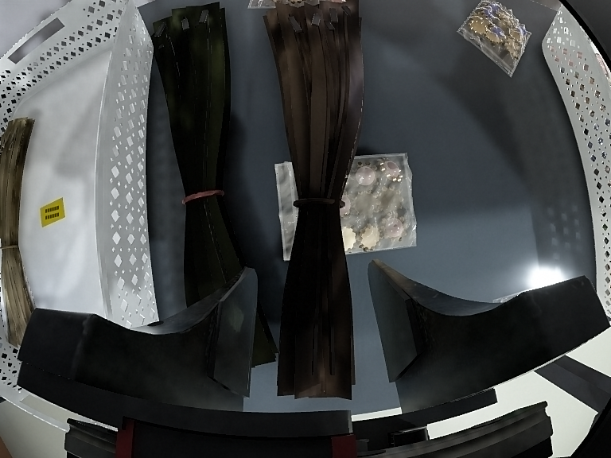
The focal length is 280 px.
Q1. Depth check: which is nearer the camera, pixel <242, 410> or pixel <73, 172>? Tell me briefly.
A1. Pixel <242, 410>, I think.

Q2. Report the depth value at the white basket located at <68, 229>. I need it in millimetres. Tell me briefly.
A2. The depth is 171 millimetres.

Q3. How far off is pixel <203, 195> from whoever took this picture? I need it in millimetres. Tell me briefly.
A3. I'd estimate 150 millimetres.

